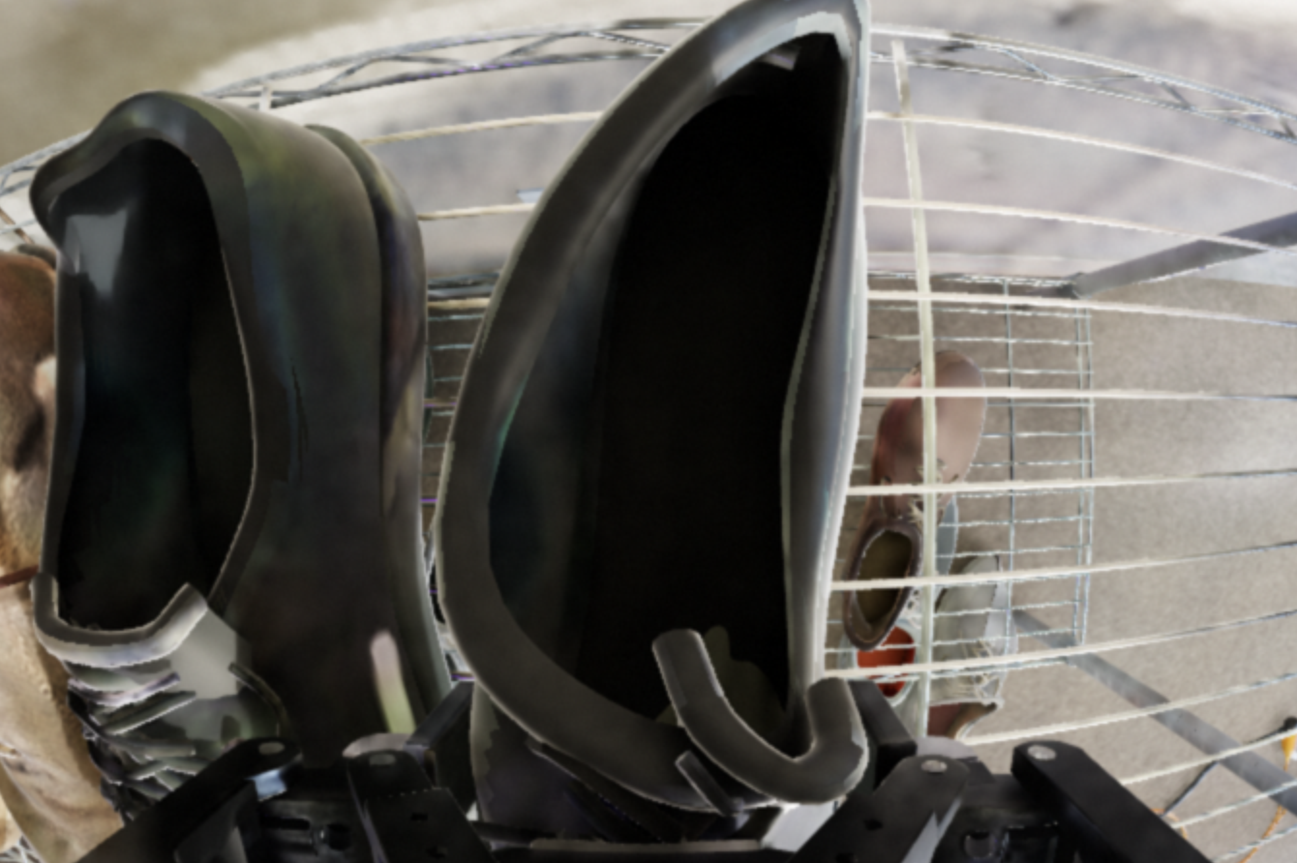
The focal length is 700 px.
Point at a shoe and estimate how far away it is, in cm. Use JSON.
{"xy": [668, 426], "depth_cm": 15.5}
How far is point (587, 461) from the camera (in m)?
0.155
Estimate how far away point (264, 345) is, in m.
0.133
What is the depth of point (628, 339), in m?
0.153
